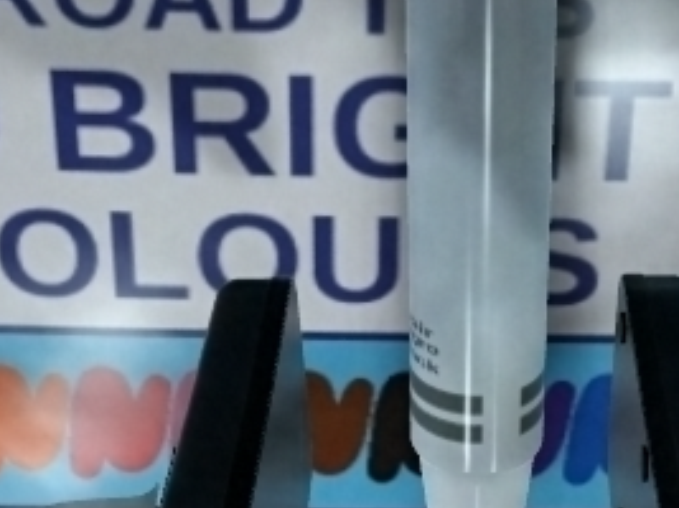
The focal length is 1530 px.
<question>How far back from the lens is the spot at pixel 230,295?</question>
<answer>Around 127 millimeters.</answer>
<question>Which object, the spot at pixel 665,481 or the spot at pixel 339,36, has more distance to the camera?</question>
<answer>The spot at pixel 339,36.</answer>
<question>Estimate the distance from the camera to the spot at pixel 326,476.</question>
<answer>Around 187 millimeters.</answer>
<question>Measure how far the spot at pixel 230,295 and the spot at pixel 265,138 are from each other.</question>
<answer>Around 42 millimeters.</answer>
<question>What's the camera's distance to the spot at pixel 362,273?</question>
<answer>Around 173 millimeters.</answer>
<question>Give me the range from the camera to the spot at pixel 375,214.</question>
<answer>Around 169 millimeters.</answer>
